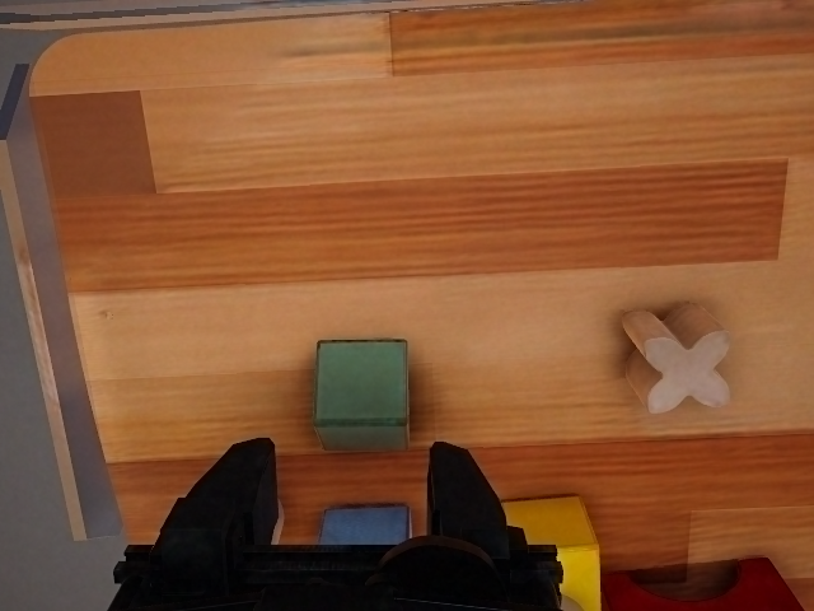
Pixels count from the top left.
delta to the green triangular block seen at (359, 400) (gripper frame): right: 0 centimetres, up: 1 centimetre and forward: 3 centimetres
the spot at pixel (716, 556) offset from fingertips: right: 13 centimetres, down: 6 centimetres and forward: 4 centimetres
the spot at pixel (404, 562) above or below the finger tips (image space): below
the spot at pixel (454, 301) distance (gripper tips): 6 centimetres
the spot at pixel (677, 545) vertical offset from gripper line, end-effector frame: down: 5 centimetres
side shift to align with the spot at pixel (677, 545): right: 11 centimetres
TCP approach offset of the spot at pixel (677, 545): 4 centimetres
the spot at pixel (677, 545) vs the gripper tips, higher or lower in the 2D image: lower
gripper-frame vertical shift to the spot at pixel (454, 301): up: 4 centimetres
